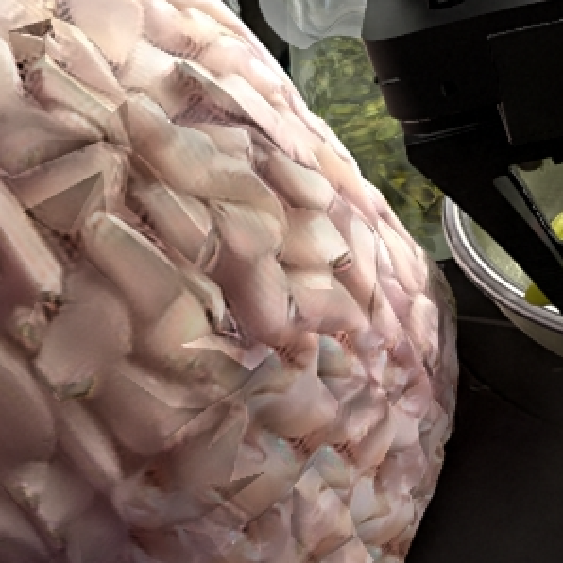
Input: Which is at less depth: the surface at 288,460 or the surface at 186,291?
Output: surface at 186,291
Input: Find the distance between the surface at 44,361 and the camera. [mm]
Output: 128
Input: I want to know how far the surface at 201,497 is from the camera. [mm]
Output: 157
